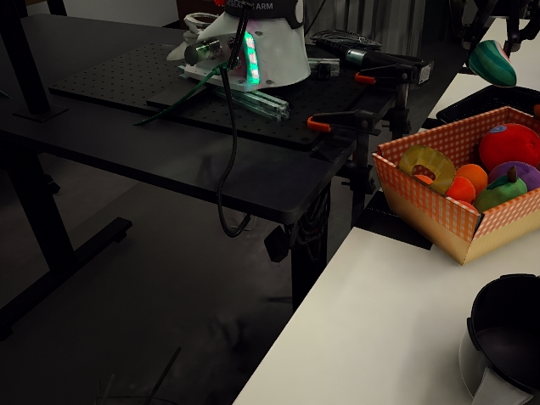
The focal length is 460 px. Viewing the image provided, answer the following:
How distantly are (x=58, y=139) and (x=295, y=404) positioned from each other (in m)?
0.55

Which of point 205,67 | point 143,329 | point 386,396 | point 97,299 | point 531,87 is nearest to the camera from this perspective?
point 386,396

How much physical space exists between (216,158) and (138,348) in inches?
38.55

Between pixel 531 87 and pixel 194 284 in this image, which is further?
pixel 194 284

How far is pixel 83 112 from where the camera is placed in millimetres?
813

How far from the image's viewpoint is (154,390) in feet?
4.25

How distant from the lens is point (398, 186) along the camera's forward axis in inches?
23.81

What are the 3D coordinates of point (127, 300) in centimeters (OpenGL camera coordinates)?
(-48.9, -33.6, -159.5)

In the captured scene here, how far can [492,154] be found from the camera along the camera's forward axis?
2.164 ft

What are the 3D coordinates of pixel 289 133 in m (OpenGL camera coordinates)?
(0.029, 0.101, -0.683)

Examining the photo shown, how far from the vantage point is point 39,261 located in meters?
1.78

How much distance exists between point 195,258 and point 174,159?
113.5 cm

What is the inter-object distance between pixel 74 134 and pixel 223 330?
0.91 metres

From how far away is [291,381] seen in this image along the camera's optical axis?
1.487 feet

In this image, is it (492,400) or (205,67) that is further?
(205,67)

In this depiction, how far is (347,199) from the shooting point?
2029 millimetres

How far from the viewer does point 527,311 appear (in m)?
0.45

